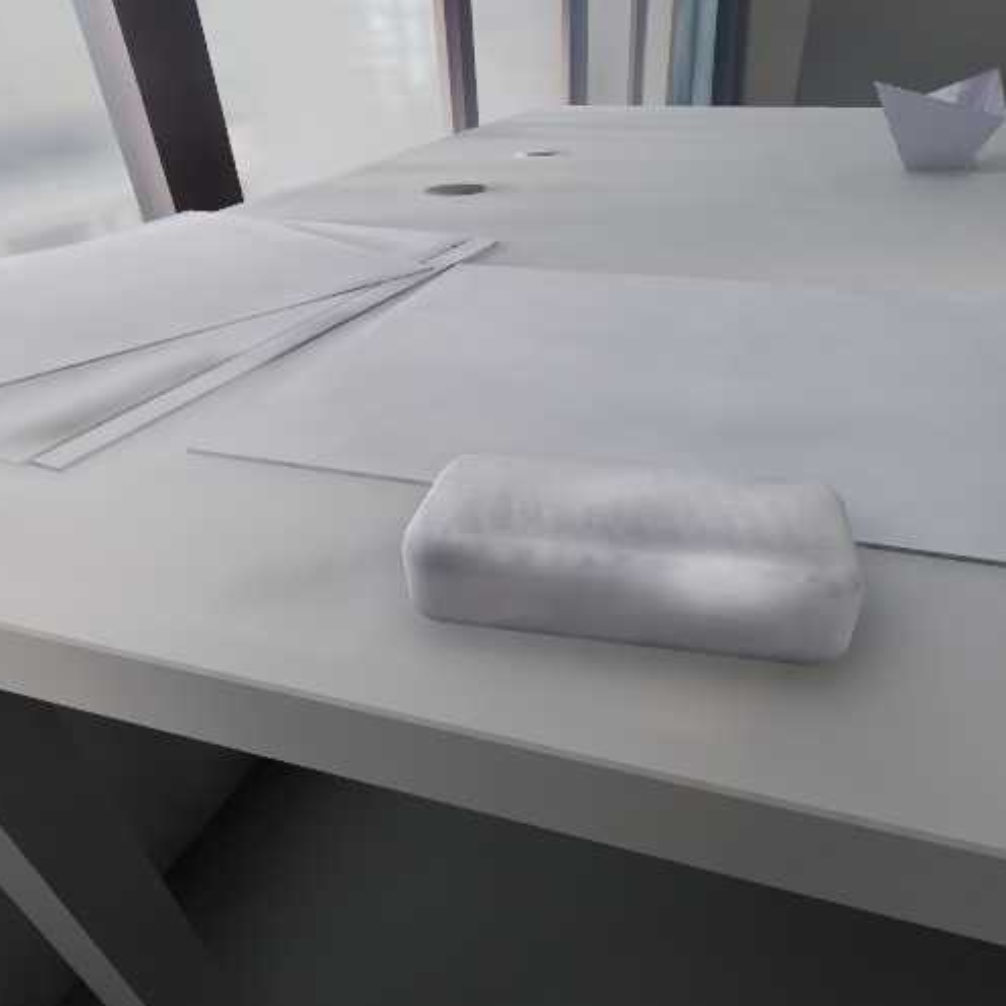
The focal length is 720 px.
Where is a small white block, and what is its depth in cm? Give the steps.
Position in the image: (739, 583)
Endpoints: (408, 526), (863, 579)
Size in the image = √((863 - 408)² + (579 - 526)²) = 458 px
True size ≈ 8.9 cm
Distance from the camera = focal length × true size / size in the image = 720 × 8.9 / 458 = 14.0 cm
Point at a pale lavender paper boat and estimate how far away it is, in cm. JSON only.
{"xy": [974, 112], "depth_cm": 56.0}
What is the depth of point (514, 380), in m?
0.262
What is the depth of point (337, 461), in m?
0.215
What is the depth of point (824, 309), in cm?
31.8
